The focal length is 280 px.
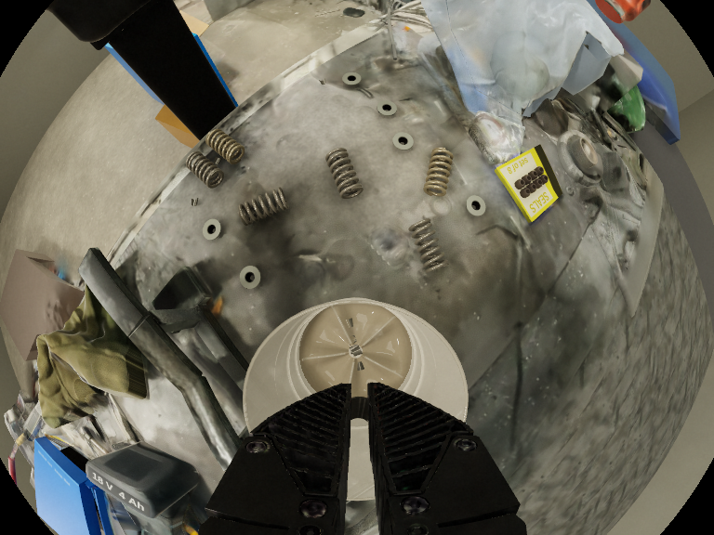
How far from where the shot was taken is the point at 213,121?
0.651 m

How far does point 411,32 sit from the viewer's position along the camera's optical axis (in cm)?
33.4

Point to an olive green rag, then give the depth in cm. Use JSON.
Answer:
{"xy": [103, 360], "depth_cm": 21.6}

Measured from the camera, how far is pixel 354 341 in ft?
0.917

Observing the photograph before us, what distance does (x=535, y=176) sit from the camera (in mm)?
285

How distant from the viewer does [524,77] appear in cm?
24.4

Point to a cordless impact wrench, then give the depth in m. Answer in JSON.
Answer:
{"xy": [144, 489], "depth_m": 0.171}

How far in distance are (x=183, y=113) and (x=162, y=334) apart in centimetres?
65.1

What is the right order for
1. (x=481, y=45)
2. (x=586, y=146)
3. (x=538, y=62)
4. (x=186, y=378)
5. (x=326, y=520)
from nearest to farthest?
(x=326, y=520)
(x=186, y=378)
(x=538, y=62)
(x=481, y=45)
(x=586, y=146)

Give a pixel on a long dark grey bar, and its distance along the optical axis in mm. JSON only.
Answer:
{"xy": [140, 327], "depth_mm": 171}

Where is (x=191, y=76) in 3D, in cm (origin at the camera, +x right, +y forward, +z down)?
(-39.5, 47.0, -45.4)

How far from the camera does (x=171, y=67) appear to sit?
0.407 m

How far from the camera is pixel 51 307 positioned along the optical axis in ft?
2.794

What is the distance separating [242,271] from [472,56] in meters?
0.383

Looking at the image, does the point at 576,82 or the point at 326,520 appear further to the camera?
the point at 576,82

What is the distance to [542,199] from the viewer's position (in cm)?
29.3

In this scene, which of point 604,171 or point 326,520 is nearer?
point 326,520

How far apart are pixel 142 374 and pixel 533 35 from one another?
2.154 ft

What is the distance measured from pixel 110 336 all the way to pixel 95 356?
1.31 inches

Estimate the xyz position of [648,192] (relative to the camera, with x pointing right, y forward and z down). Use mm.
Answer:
(531, 293, -136)
